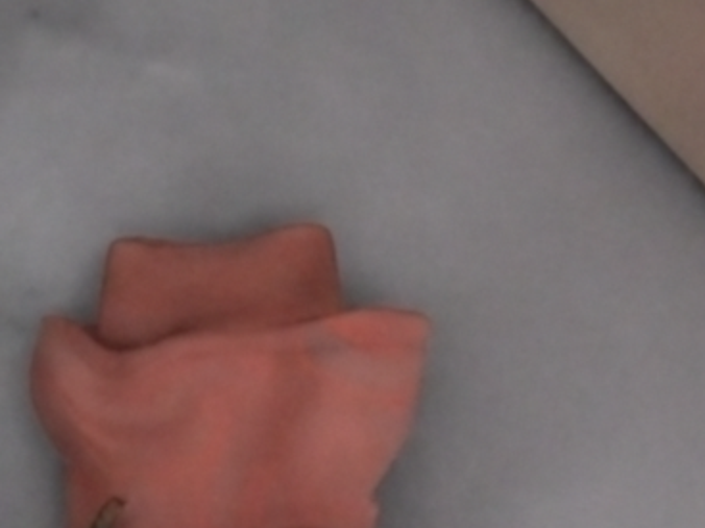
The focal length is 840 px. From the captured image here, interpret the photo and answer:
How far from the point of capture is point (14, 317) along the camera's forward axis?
0.216 m

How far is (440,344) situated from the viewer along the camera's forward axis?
0.230 meters

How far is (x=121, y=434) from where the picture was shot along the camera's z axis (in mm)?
182

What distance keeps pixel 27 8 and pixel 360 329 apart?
12.9cm

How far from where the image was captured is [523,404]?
9.12 inches

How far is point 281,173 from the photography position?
0.747ft

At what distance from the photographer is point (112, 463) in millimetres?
184

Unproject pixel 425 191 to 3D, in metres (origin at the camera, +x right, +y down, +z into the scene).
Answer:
(0.019, -0.020, 0.232)

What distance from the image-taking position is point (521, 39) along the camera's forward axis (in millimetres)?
239

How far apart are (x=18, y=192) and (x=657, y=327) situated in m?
0.177

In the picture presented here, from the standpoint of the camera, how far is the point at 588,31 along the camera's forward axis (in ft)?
0.731

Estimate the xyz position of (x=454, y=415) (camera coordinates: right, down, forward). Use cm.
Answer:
(2.6, 4.0, 22.9)

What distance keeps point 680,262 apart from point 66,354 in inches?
6.47

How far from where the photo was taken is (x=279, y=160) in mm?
228

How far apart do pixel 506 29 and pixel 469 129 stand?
1.21 inches

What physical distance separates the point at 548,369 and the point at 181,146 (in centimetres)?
11.6

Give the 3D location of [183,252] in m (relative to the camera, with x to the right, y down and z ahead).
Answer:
(-0.039, -0.003, 0.191)
